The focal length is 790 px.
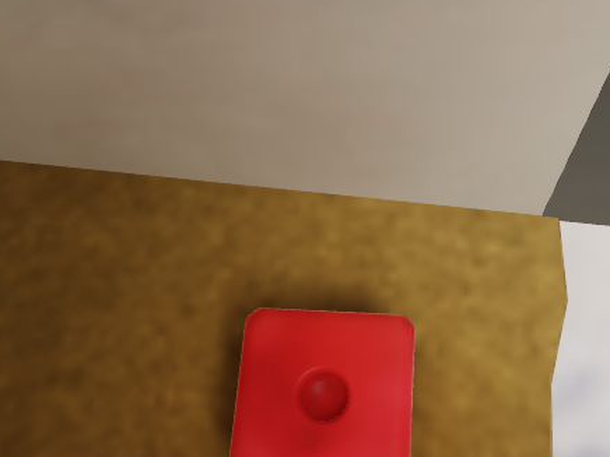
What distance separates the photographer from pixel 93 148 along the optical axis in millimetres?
196

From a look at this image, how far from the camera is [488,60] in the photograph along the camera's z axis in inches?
5.16

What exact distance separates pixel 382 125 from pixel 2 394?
0.355ft

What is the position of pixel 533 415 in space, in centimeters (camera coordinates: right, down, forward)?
(5.2, 4.3, 17.7)

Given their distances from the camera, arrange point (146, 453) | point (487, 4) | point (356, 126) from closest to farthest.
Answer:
1. point (487, 4)
2. point (356, 126)
3. point (146, 453)

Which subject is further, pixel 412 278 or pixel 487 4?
pixel 412 278

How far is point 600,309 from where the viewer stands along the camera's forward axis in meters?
0.185

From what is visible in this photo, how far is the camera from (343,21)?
0.419 ft

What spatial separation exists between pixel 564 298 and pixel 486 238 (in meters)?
0.024

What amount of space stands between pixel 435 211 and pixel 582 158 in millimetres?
45

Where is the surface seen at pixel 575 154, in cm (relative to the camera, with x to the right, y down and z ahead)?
(5.6, -1.5, 15.8)

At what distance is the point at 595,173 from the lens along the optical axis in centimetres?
16.5

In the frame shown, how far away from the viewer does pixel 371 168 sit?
0.181 m

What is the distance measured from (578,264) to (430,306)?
0.126ft

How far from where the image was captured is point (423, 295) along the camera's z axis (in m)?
0.189

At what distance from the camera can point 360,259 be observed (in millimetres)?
194

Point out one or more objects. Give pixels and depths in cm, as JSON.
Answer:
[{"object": "red block", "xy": [316, 429], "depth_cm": 14.8}]

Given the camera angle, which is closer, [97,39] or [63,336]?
[97,39]
